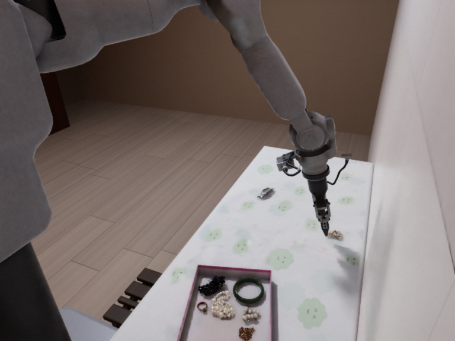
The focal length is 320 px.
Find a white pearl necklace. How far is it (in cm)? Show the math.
Position in the image: (218, 311)
Edge pixels: (210, 308), (229, 303)
Span in pixels = sqrt((229 - 210)^2 + (308 - 303)^2) = 20 px
Actual span: about 4.7 cm
Distance from the camera = focal length * actual span / span in pixels = 320 * 4.7 / 20 = 75.2 cm
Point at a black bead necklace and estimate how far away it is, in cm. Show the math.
Position in the image: (218, 283)
Edge pixels: (202, 293), (224, 277)
Span in pixels = sqrt((224 - 202)^2 + (293 - 277)^2) = 27 px
Actual span: about 6.6 cm
Distance from the camera = focal length * actual span / span in pixels = 320 * 6.6 / 27 = 78.2 cm
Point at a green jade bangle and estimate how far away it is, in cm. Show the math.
Position in the image: (244, 300)
Edge pixels: (232, 290), (264, 290)
Span in pixels = 264 - 232 = 32 px
Actual span: about 7.5 cm
Distance from the camera = focal length * actual span / span in pixels = 320 * 7.5 / 32 = 75.0 cm
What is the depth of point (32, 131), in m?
0.479
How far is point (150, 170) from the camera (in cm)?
243.6
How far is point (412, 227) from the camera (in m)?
0.346
